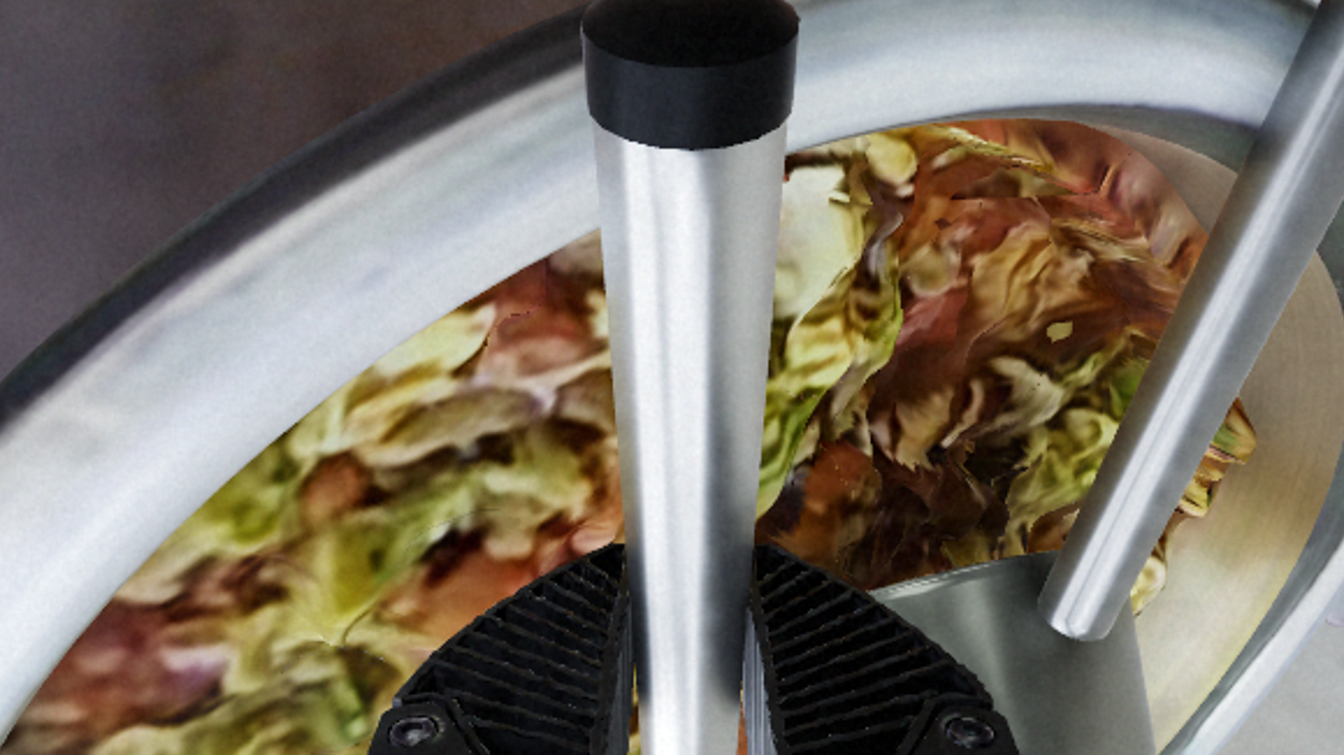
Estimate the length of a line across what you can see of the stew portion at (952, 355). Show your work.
Physical span: about 12.1 cm
Opposite edges: (835, 463), (1157, 169)
Span in the image = sqrt((1157 - 835)^2 + (463 - 169)^2) = 436 px
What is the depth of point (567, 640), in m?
0.131
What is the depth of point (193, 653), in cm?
24.2
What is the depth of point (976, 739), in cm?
11.1
